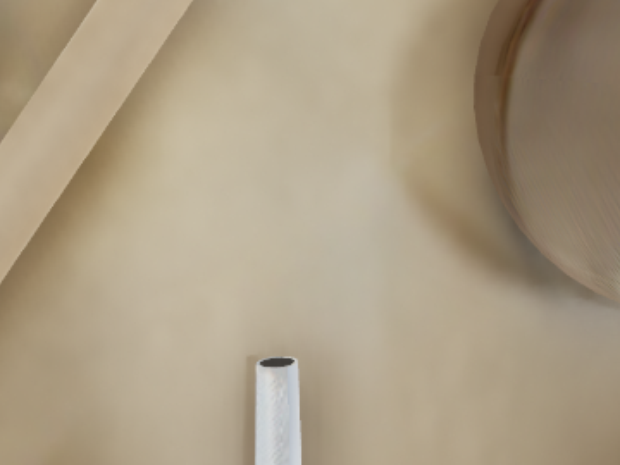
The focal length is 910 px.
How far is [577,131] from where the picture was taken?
8.1 centimetres

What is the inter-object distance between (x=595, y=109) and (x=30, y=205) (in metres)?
0.061

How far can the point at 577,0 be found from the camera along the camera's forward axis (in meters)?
0.085

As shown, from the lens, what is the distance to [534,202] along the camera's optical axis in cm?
9.8

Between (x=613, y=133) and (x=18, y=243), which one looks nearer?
(x=613, y=133)

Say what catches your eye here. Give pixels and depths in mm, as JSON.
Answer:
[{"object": "silver metal tube", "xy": [271, 405], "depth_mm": 105}]

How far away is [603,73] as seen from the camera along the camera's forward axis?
2.99 inches

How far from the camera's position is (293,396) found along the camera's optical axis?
0.350 ft

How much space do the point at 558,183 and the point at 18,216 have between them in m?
0.058

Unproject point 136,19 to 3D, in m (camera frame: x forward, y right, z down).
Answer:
(0.099, -0.019, -0.023)

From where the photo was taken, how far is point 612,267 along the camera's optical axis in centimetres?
8.8

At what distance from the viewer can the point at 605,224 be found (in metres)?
0.082

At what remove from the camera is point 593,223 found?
0.085 meters

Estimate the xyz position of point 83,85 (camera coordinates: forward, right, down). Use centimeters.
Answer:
(9.9, -2.5, -1.6)

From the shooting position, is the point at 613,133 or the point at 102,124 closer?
the point at 613,133

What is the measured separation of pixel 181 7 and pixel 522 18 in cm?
3.8
